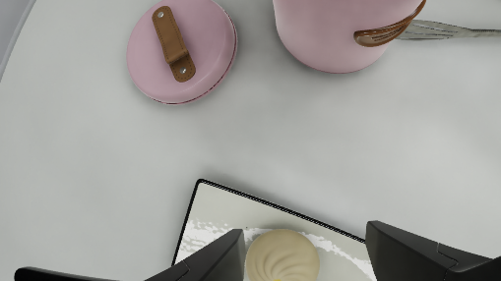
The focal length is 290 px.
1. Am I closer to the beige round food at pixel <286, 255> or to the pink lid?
beige round food
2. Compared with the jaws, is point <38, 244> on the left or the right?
left
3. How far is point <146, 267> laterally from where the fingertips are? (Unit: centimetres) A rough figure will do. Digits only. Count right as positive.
-15
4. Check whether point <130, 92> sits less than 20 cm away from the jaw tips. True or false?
false
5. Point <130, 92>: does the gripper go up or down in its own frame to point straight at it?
up
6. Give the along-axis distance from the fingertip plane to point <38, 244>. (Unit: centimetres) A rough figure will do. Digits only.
15
